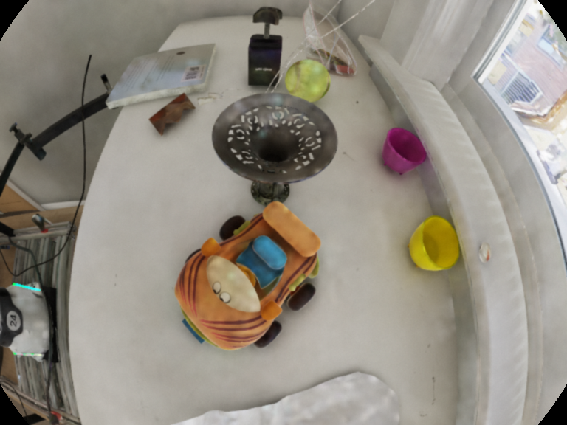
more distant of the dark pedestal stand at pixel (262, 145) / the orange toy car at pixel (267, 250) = the dark pedestal stand
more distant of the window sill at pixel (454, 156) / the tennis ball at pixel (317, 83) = the tennis ball
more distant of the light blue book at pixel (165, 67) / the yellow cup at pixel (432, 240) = the light blue book
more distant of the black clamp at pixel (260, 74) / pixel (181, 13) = pixel (181, 13)
